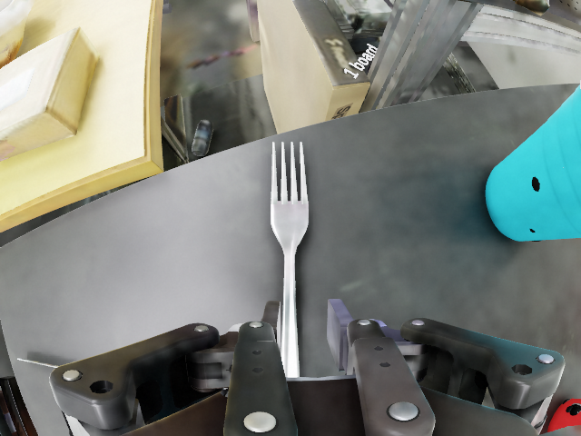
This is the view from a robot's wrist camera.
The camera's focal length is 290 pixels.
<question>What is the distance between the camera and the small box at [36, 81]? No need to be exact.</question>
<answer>5 in</answer>
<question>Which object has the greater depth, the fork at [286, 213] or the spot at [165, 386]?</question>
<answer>the fork at [286, 213]</answer>
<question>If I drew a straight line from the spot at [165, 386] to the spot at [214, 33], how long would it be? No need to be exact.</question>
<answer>55 in</answer>
